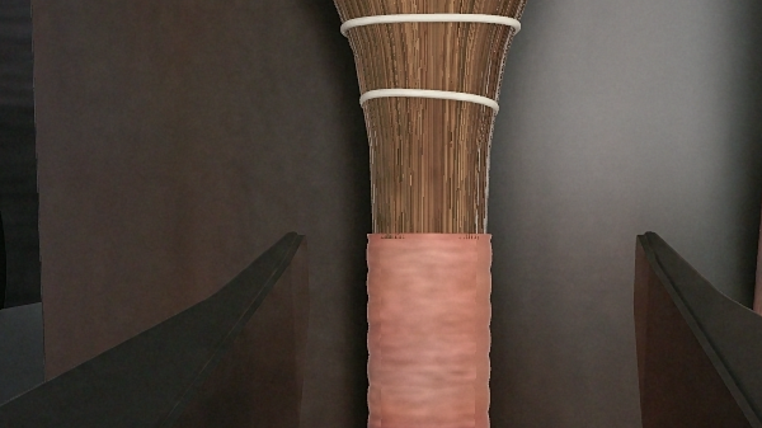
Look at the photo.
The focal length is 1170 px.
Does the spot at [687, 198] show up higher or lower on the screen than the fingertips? Higher
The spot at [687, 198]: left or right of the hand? Right
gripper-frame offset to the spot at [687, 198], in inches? Right: 2.0 in, then down: 0.7 in, then forward: 4.3 in
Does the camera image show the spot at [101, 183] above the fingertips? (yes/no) Yes
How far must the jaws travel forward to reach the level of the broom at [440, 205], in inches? 3.1 in
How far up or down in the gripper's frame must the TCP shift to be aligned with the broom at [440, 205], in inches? Down: 0.4 in
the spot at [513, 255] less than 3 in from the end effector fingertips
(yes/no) No
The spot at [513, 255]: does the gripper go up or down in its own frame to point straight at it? Down
